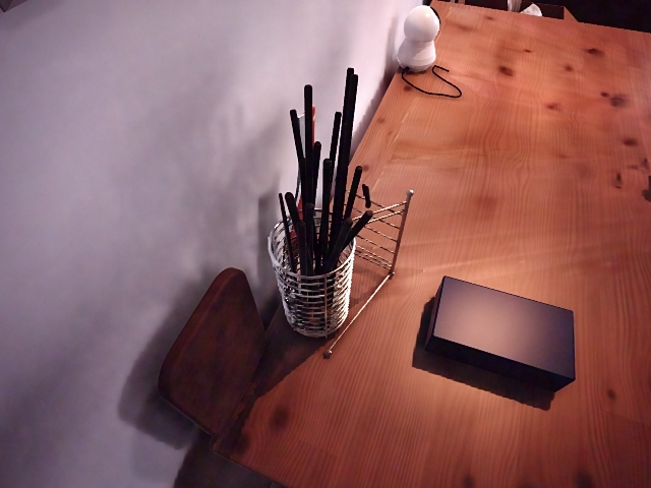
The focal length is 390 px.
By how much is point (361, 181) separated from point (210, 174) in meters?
0.373

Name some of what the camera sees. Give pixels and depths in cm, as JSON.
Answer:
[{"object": "wooden board", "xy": [205, 365], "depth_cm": 32.4}, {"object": "black chopstick", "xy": [324, 212], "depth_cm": 34.1}]

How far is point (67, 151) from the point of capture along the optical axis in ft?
0.609

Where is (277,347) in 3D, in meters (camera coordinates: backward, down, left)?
(-0.476, 0.127, 0.060)

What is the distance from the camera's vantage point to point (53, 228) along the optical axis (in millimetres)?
190

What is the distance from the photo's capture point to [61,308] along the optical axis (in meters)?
0.208

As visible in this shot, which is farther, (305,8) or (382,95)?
(382,95)

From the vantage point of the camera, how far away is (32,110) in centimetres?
16.5

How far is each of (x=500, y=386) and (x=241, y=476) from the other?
0.465 meters

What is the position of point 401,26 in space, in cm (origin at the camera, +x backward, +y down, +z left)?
(-88.1, -49.5, -17.3)

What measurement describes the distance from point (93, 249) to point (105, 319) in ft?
0.168

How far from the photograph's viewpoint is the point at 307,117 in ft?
0.967

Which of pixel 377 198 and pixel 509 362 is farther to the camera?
pixel 377 198

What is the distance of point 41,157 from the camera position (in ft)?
0.571

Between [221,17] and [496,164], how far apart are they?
0.542 metres

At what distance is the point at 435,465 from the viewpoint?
0.398 meters

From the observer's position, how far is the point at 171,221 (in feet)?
0.910

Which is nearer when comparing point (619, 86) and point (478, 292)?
point (478, 292)
